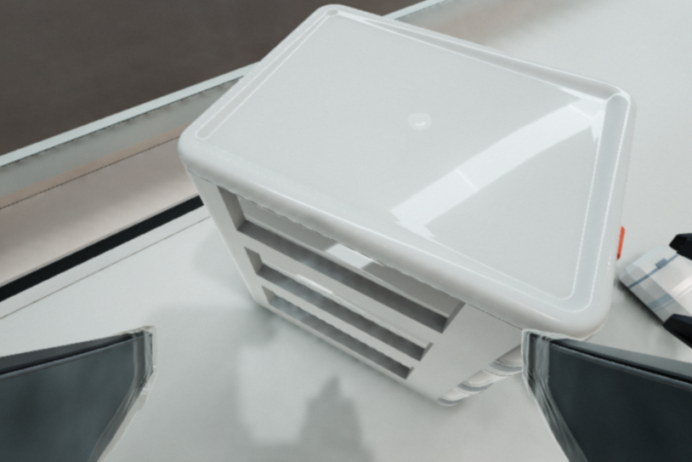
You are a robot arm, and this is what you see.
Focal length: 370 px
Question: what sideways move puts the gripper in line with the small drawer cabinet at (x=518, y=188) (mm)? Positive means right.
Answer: +67

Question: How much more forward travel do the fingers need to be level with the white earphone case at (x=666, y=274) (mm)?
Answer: 175

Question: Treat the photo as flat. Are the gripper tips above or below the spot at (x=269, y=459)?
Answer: above

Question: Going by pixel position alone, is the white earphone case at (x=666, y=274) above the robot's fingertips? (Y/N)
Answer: Y

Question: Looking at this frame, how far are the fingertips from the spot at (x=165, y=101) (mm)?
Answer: 390

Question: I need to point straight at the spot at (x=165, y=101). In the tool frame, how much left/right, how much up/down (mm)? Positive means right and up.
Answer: (-188, +139)

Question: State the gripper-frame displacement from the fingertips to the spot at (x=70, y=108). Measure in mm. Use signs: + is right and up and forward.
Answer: (-240, +116, +245)

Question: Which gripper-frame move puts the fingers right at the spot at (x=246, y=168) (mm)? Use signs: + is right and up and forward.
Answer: (-35, +48, +54)

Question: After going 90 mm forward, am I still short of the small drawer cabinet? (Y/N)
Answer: N

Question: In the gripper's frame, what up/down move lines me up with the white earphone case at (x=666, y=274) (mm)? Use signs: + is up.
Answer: -17

